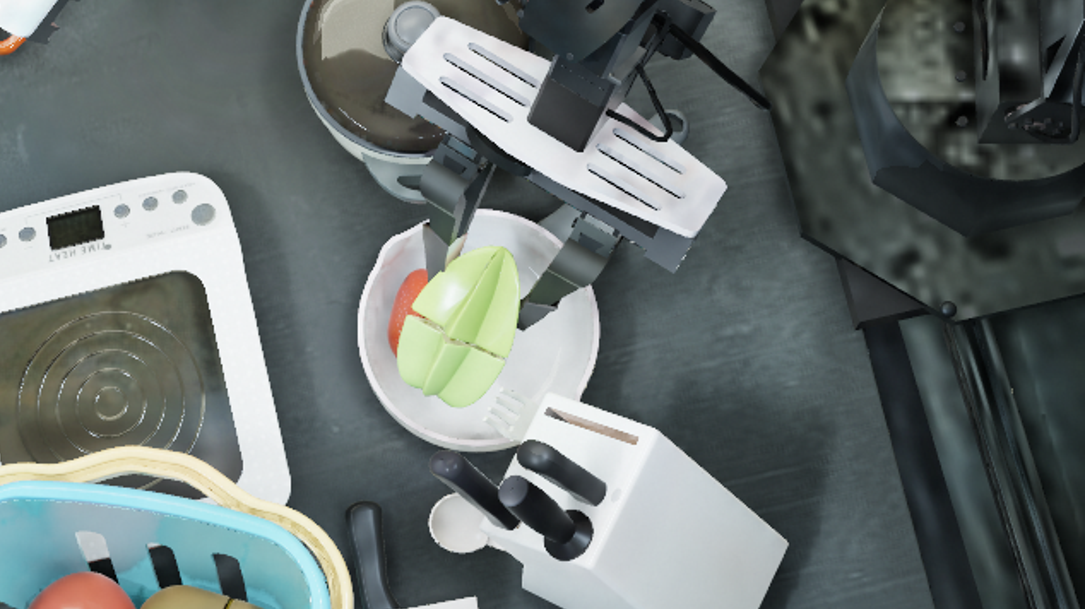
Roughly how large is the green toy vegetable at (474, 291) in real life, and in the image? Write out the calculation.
Physical span ≈ 4.8 cm
Edges: (457, 340), (492, 244)
Apparent span = sqrt((492 - 457)^2 + (340 - 244)^2) = 102 px
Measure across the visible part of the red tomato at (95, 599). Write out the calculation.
Physical span ≈ 4.4 cm
Edges: (38, 593), (133, 604)
Apparent span = sqrt((133 - 38)^2 + (604 - 593)^2) = 96 px
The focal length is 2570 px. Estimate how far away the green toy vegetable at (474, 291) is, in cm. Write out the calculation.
Distance from the camera = focal length * physical span / apparent span = 2570 * 4.8 / 102 = 120.9 cm
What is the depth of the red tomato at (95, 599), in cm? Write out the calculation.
Distance from the camera = focal length * physical span / apparent span = 2570 * 4.4 / 96 = 117.8 cm
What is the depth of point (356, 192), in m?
1.286
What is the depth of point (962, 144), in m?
1.173
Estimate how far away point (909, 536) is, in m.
1.233
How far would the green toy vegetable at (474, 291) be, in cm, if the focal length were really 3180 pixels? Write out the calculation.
Distance from the camera = focal length * physical span / apparent span = 3180 * 4.8 / 102 = 149.6 cm
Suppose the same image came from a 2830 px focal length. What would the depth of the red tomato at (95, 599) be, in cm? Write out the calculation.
Distance from the camera = focal length * physical span / apparent span = 2830 * 4.4 / 96 = 129.7 cm
